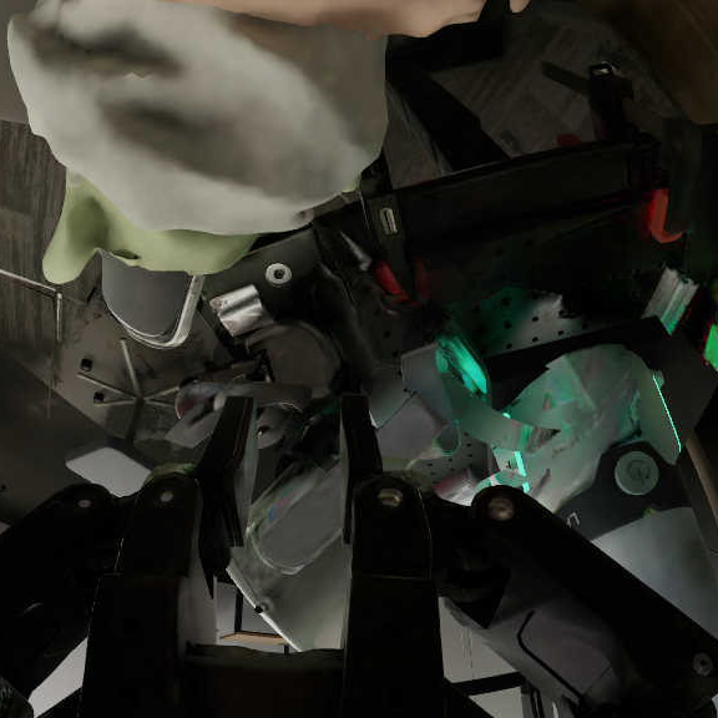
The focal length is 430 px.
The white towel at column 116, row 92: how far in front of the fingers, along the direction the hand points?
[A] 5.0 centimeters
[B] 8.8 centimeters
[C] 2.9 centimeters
[A]
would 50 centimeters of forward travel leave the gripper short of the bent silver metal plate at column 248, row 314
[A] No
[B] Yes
[A]
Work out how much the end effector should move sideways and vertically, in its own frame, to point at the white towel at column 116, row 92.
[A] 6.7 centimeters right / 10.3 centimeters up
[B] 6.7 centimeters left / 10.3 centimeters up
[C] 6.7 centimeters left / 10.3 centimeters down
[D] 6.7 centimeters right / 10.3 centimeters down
[B]
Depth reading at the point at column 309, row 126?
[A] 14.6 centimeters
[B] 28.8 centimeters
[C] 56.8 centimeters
[A]
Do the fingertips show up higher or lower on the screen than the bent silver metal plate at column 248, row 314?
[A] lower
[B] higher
[A]
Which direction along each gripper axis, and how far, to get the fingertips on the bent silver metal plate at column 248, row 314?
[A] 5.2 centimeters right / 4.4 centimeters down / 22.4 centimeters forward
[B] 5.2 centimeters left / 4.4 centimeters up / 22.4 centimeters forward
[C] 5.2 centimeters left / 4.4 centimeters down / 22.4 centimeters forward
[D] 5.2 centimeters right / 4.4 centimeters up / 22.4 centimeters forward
[C]
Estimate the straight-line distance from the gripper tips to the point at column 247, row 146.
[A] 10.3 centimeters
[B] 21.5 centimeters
[A]
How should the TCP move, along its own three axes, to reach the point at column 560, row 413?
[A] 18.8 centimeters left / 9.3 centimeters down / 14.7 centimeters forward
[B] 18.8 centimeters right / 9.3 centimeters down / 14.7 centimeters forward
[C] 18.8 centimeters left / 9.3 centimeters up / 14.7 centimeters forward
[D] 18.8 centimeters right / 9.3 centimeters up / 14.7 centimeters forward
[B]
